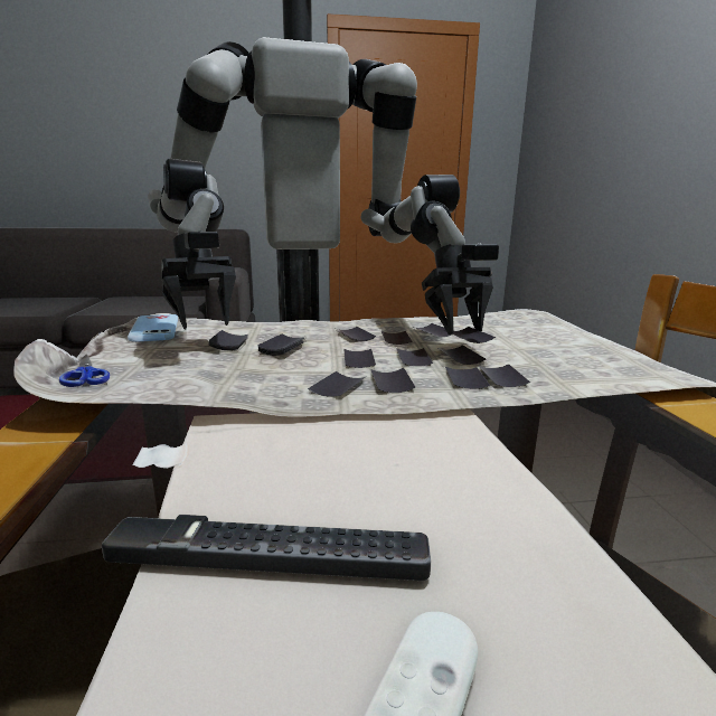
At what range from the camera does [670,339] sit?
73.01 inches

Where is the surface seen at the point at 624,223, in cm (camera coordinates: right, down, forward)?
(123.3, -62.3, 211.2)

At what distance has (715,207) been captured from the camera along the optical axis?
163.7cm

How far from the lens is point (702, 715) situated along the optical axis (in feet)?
0.741

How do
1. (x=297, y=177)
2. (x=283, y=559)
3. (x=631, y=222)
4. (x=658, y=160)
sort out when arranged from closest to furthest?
(x=283, y=559) → (x=297, y=177) → (x=658, y=160) → (x=631, y=222)

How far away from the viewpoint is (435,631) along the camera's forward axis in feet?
0.825

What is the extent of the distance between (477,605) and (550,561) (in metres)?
0.074

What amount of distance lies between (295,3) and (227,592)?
1.072 meters

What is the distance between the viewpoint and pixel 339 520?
36.4 cm

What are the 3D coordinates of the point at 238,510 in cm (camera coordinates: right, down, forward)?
(-9.8, 12.5, 37.5)

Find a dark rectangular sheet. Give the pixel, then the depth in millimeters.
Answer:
(333, 384), 633 millimeters

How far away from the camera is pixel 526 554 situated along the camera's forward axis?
331 millimetres

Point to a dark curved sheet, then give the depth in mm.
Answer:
(474, 379), 652 mm

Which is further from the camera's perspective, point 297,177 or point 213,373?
point 297,177

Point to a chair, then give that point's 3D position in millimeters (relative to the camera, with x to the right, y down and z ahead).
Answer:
[700,321], at (542, -57, 722)

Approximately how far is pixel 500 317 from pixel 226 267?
58.4cm

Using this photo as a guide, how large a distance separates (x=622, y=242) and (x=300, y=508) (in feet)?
7.443

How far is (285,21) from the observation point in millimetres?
941

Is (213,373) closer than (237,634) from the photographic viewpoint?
No

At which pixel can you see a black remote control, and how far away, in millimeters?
[150, 548], 311 millimeters

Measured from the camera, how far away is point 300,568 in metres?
0.307
